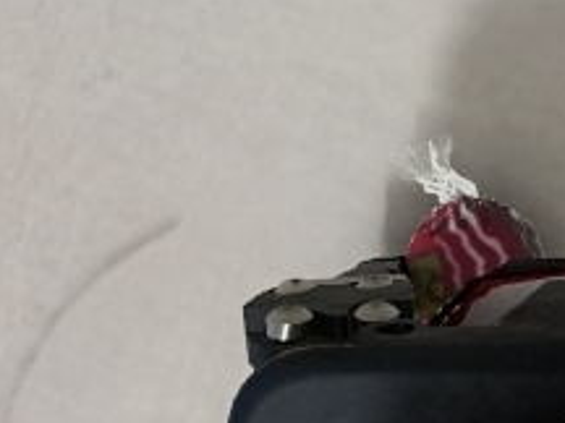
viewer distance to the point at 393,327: 4 in
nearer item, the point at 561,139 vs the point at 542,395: The point at 542,395
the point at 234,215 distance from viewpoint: 9 in
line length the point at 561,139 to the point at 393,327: 4 in
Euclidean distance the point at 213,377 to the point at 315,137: 2 in
